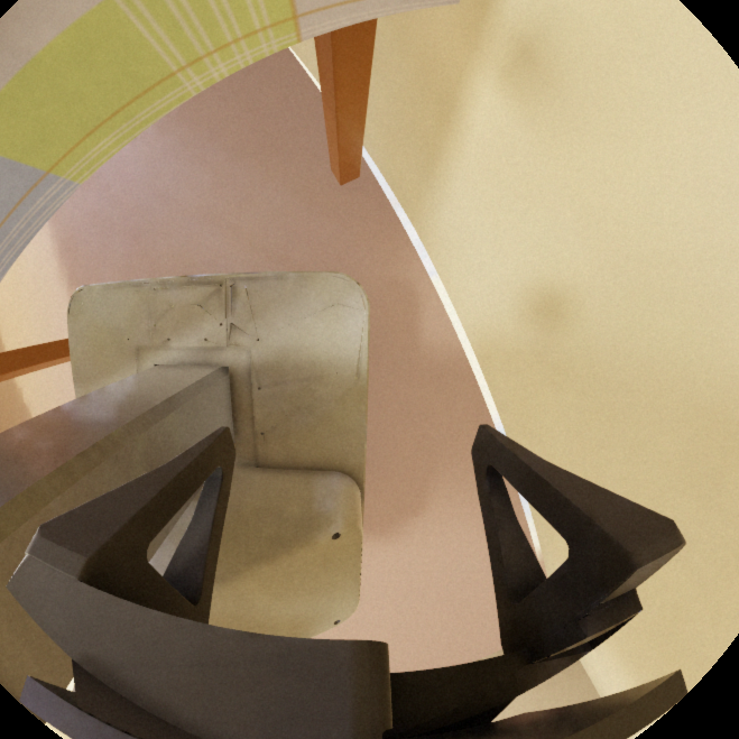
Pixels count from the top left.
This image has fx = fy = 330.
camera-to-spot at pixel column 163, row 289 distance:
0.389 m
distance between the spot at pixel column 358, row 443 and the spot at pixel column 271, row 471:
0.130 m
the spot at pixel column 229, row 284 → the spot at pixel column 199, row 543 length:
0.372 m
measured depth of the spot at pixel column 229, row 284:
0.394 m
camera-to-spot at pixel column 513, row 515 distance:
0.096 m
